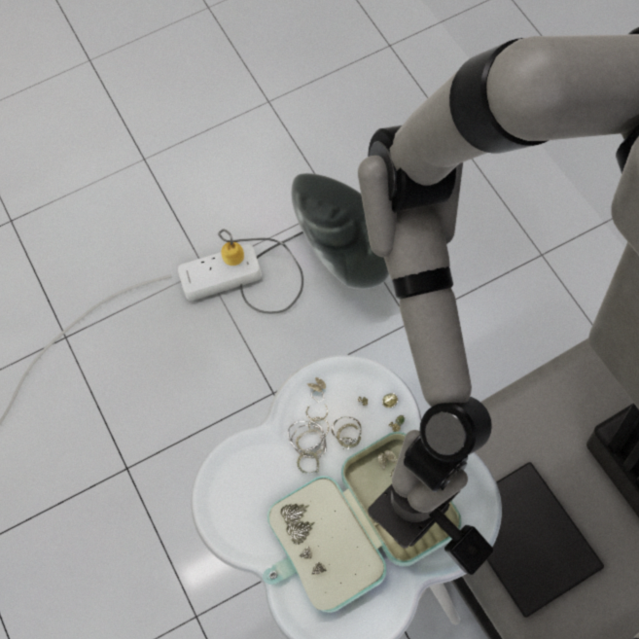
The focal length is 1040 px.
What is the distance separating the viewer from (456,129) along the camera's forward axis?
0.910 meters

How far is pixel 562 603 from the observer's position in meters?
1.586

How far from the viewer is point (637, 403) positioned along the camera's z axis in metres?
1.120

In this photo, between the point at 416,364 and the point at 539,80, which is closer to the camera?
the point at 539,80

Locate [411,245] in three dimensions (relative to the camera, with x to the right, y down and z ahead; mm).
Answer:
(97, -78, 1092)

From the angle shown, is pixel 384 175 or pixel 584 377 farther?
pixel 584 377

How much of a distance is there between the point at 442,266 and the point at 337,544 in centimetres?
44.1

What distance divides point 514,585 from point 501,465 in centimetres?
19.3

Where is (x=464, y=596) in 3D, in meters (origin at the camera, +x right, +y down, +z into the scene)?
(0.238, 0.454, 1.702)

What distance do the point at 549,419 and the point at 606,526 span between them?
0.194 metres

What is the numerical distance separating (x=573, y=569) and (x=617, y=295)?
2.313 ft

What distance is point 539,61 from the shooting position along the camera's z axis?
2.636ft

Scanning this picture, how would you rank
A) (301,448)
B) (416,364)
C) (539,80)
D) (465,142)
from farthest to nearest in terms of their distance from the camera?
(301,448), (416,364), (465,142), (539,80)

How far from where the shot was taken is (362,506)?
136.2cm

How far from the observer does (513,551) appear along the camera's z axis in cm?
161.7

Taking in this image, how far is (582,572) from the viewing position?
1.597 metres

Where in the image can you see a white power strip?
(201, 277)

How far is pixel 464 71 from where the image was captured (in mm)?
879
